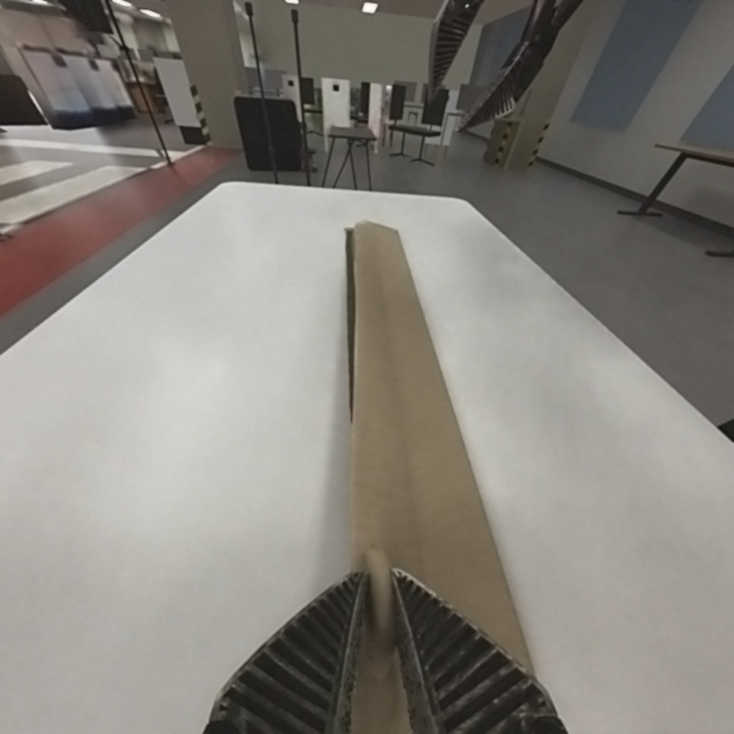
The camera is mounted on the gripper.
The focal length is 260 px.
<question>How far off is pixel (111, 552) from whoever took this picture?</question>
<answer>13.3 cm</answer>
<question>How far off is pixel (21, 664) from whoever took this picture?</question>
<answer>10.6 cm</answer>
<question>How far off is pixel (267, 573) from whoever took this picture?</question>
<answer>13.2 cm</answer>
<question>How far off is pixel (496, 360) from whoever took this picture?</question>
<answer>25.6 cm</answer>
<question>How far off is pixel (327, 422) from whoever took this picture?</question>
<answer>19.4 cm</answer>
